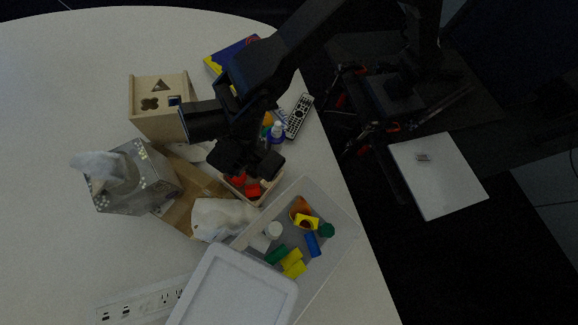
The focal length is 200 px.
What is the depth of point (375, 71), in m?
0.619
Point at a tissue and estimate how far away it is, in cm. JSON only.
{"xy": [107, 164], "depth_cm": 35.4}
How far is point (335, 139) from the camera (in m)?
1.601
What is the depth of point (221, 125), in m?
0.293
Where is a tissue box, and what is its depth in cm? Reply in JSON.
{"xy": [153, 177], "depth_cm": 38.3}
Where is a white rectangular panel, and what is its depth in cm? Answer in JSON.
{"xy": [435, 162], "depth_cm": 53.8}
